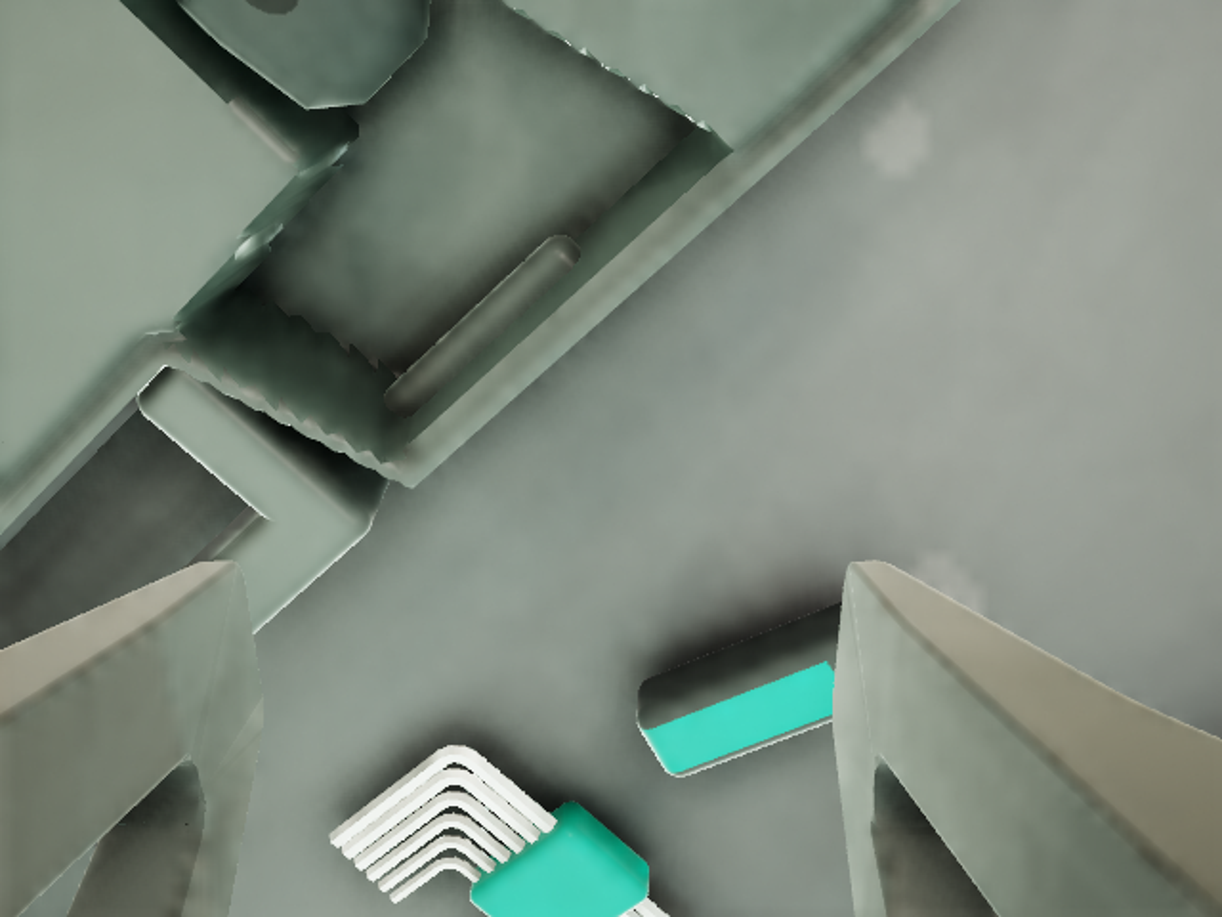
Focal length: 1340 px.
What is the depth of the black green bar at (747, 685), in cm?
19.9
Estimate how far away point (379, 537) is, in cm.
20.2
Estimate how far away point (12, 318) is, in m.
0.156
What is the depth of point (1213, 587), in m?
0.199
